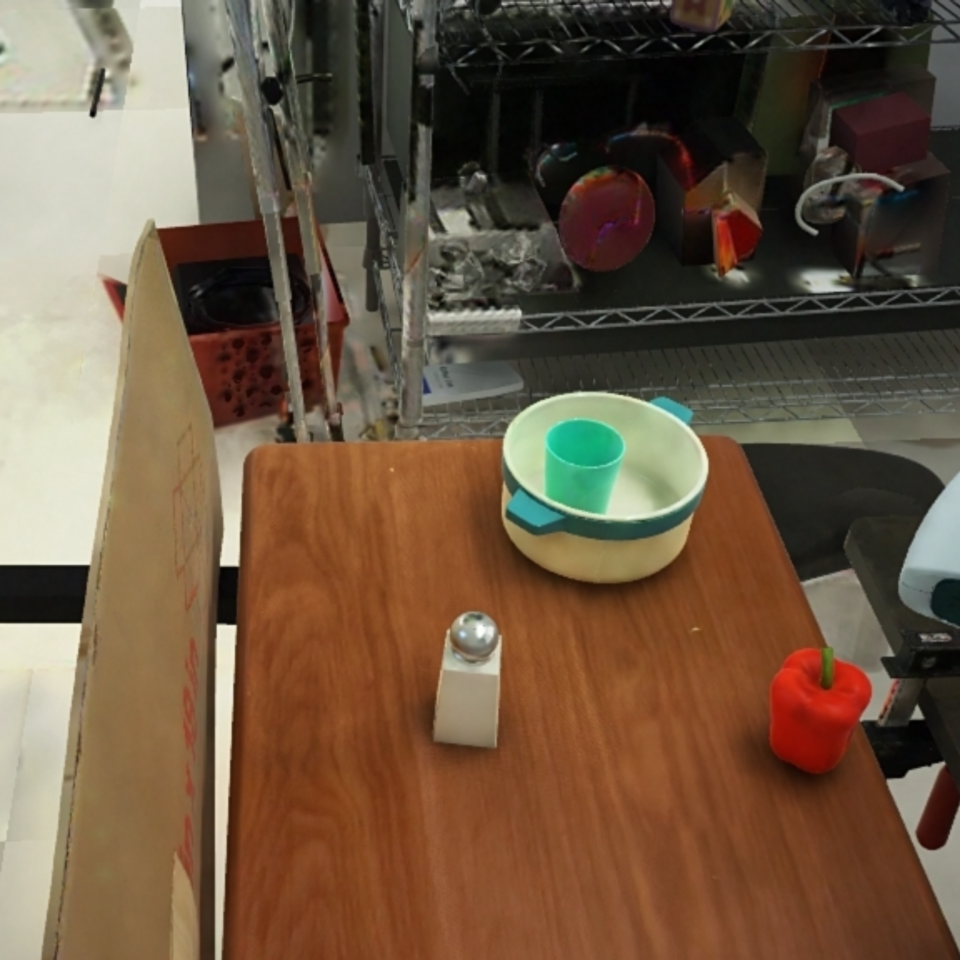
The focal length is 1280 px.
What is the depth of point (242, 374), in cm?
207.1
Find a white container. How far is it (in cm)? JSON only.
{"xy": [474, 659], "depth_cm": 65.7}
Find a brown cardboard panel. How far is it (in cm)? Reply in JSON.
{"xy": [134, 660], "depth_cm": 60.1}
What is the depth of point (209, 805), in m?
0.76
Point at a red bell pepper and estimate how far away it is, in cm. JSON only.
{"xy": [810, 724], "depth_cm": 64.6}
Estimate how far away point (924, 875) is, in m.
0.63
